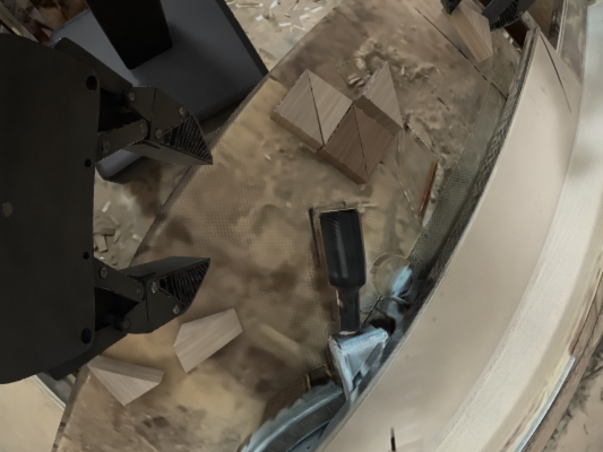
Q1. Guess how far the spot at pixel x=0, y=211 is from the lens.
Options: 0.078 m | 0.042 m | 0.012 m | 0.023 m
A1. 0.042 m

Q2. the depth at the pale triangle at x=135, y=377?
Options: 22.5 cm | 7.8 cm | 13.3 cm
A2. 22.5 cm

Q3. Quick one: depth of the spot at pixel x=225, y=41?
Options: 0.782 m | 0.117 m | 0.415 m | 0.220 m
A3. 0.782 m

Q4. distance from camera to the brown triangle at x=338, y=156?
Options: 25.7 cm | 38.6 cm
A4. 25.7 cm

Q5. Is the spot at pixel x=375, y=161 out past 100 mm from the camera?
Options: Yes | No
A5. Yes

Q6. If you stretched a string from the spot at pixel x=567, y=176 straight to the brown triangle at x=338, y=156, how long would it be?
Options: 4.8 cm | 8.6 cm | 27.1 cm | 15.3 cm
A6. 27.1 cm

